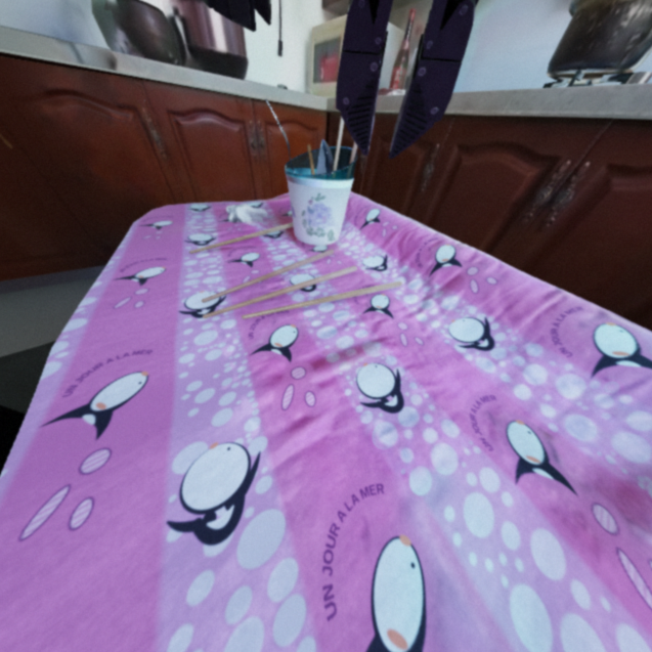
Q1. Quick one: depth of the sauce bottle at (401, 74), in centimetres?
A1. Looks like 97 cm.

Q2. How far is the wooden chopstick at (379, 289) from me, looking through this camera, in centimetres?
A2. It's roughly 29 cm from the lens.

Q3. From where the camera stands, is the crumpled white tissue at (237, 210) or point (336, 150) closer?
A3. Point (336, 150) is closest.

